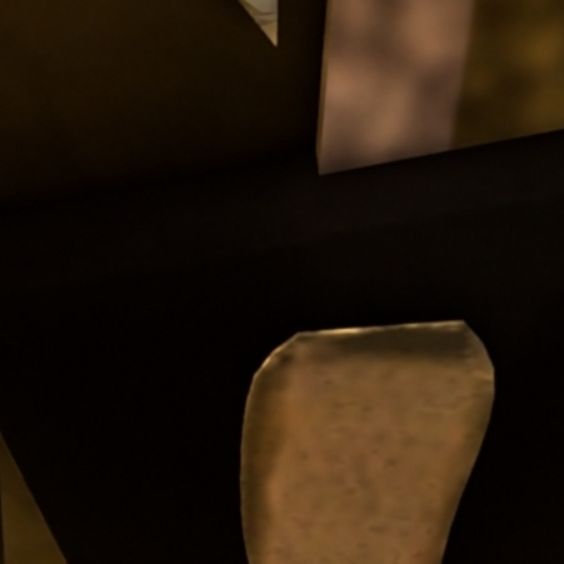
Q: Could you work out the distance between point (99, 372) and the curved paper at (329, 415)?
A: 4.8 centimeters.
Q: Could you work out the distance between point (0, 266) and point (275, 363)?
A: 5.7 centimeters.
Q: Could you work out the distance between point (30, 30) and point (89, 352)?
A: 6.4 centimeters.
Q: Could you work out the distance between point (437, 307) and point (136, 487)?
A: 8.1 centimeters.
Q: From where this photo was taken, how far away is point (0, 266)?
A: 21.0 centimeters.
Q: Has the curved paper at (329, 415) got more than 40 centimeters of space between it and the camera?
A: No.
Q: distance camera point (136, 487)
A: 24.2 centimeters.
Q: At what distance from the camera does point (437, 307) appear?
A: 21.0 centimeters.
